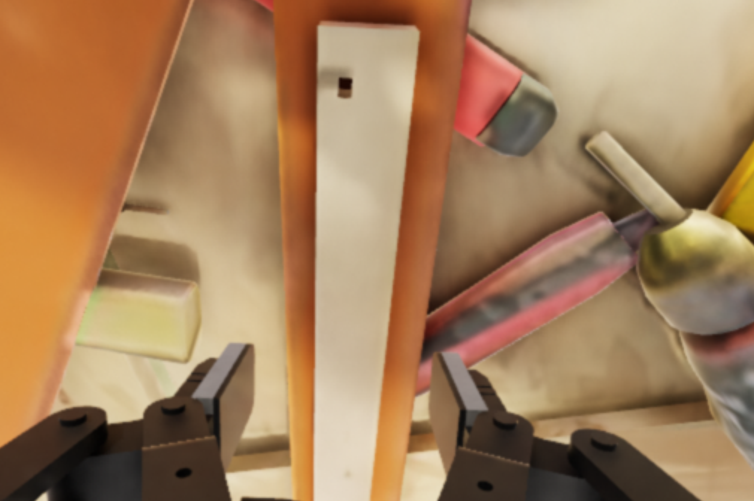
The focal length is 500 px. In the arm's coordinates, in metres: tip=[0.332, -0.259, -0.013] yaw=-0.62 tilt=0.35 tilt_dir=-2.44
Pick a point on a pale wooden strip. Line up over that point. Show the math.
Pale wooden strip: pixel (357, 246)
Spot straight below the gripper: (360, 277)
Offset right in the image ≈ -0.001 m
Offset up in the image ≈ 0.014 m
Image right, in the arm's axes = (cos(yaw), sin(yaw)) = (cos(-0.62), sin(-0.62)) = (0.814, -0.581)
Image up, in the arm's axes = (-sin(yaw), cos(yaw)) = (0.581, 0.814)
Move = offset right × image right + offset up × image up = -0.001 × (0.814, -0.581) + 0.014 × (0.581, 0.814) = (0.007, 0.012) m
Target = tip + move = (0.332, -0.259) + (0.007, 0.012) = (0.339, -0.247) m
Distance to move = √(0.007² + 0.012²) = 0.014 m
Lined up before the move (within 0.02 m)? 0.014 < 0.02, so yes
